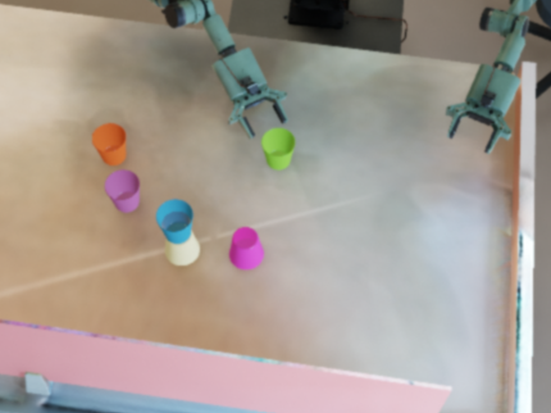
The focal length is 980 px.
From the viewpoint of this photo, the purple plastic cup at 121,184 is 2.26 m away.
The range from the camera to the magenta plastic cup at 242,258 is 2.16 m.
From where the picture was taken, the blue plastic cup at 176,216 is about 2.12 m away.
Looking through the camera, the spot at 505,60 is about 2.21 m away.
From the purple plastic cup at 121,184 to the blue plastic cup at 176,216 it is 0.21 m.
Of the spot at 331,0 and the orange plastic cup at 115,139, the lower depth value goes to the orange plastic cup at 115,139.
